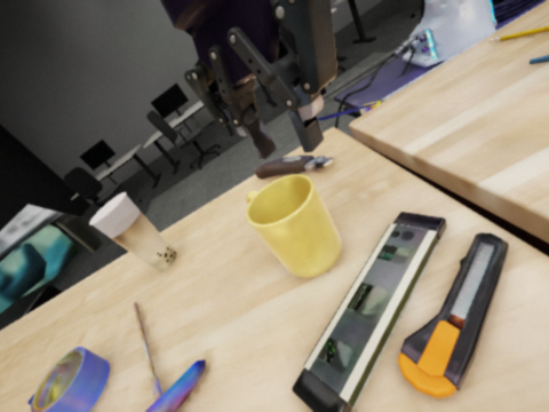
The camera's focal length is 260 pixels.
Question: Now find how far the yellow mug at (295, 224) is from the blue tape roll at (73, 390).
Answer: 36.9 centimeters

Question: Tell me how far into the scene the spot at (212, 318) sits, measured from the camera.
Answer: 34.9 centimeters

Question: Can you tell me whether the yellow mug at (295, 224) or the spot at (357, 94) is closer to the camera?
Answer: the yellow mug at (295, 224)

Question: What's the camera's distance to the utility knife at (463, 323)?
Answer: 21.6 centimeters

